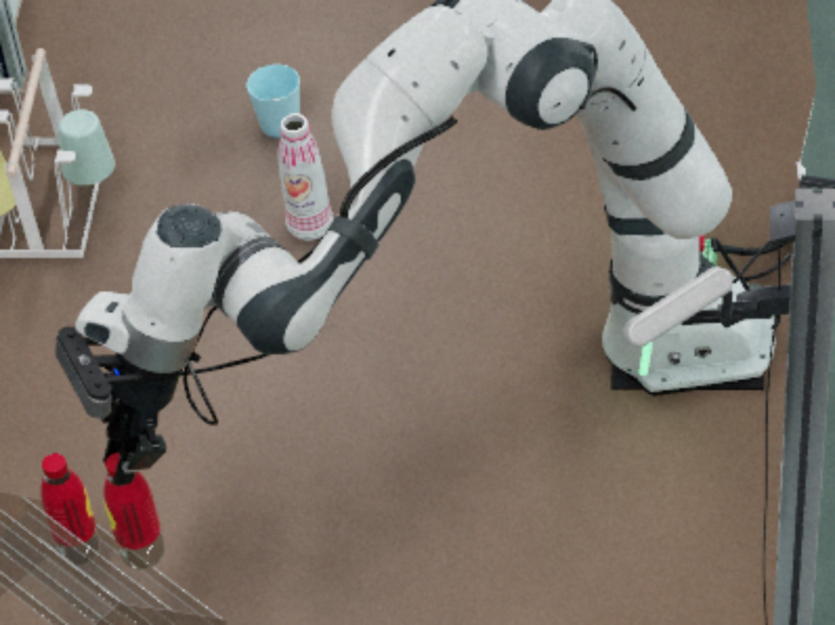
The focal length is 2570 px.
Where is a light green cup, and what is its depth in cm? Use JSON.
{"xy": [93, 154], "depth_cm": 359.1}
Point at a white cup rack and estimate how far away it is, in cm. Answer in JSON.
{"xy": [53, 105], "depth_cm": 371.9}
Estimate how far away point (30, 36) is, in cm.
394.6
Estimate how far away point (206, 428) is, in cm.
342.0
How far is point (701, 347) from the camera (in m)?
3.33
